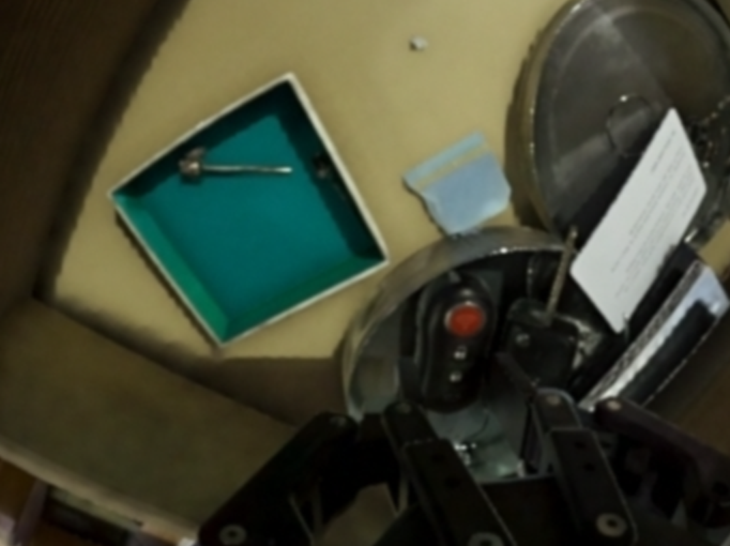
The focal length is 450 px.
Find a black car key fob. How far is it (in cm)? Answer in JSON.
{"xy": [455, 299], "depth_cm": 15.8}
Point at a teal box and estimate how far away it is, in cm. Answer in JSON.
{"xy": [306, 235], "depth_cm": 15.9}
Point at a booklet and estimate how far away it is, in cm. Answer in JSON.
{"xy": [691, 363], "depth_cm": 14.3}
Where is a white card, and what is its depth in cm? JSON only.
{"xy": [665, 184], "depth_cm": 14.9}
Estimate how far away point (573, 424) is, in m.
0.109
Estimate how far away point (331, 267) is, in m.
0.167
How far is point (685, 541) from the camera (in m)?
0.067
